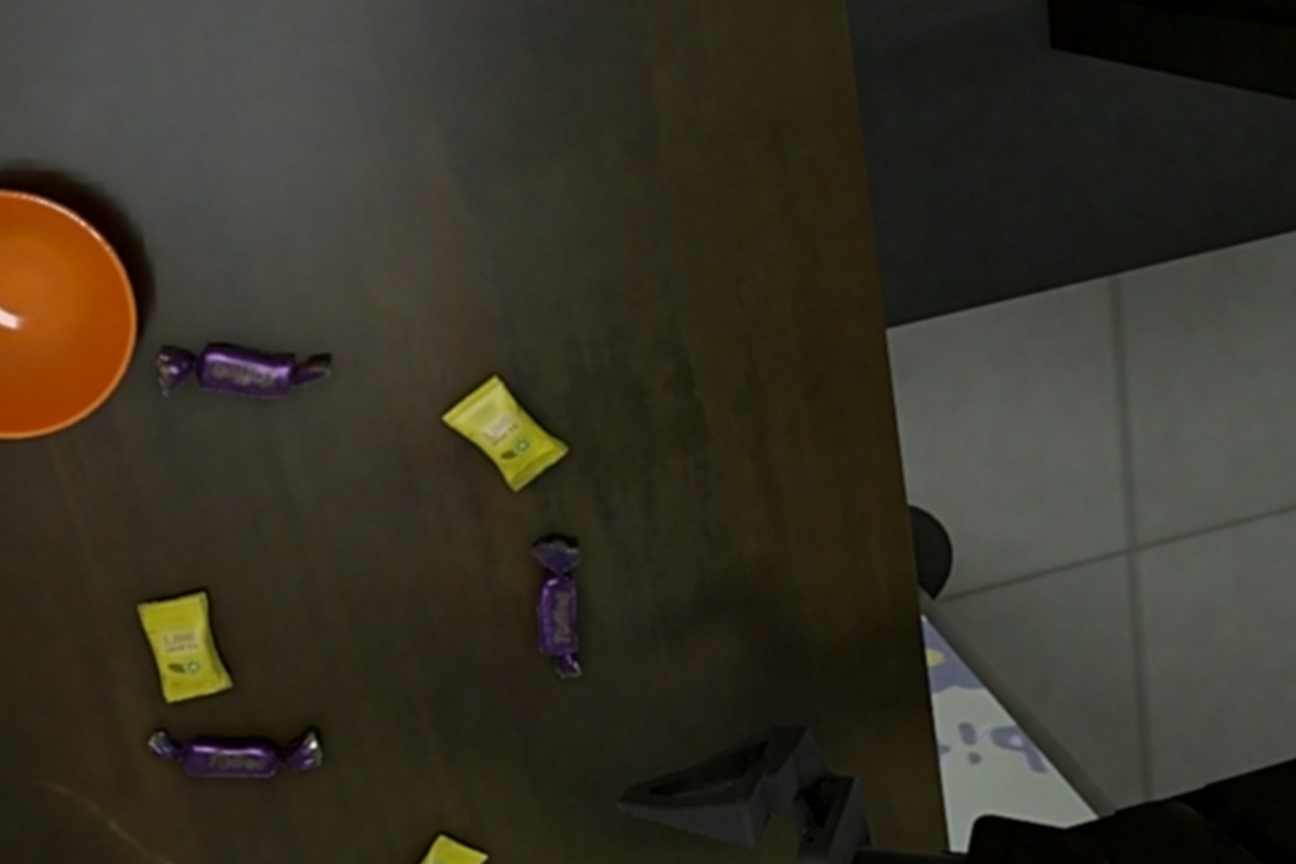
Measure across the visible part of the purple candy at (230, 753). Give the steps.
Physical size ≈ 9.2 cm
Opposite edges: (153, 754), (321, 752)
Apparent size = √((321 − 153)² + (754 − 752)²) = 168 px
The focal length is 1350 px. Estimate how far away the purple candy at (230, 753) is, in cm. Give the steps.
Depth = focal length × physical size / apparent size = 1350 × 9.2 / 168 = 73.9 cm
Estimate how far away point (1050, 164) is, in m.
1.251
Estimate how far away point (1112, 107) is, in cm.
124.2
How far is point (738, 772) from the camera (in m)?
0.611
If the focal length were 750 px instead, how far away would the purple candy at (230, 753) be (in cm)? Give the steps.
Depth = focal length × physical size / apparent size = 750 × 9.2 / 168 = 41.1 cm
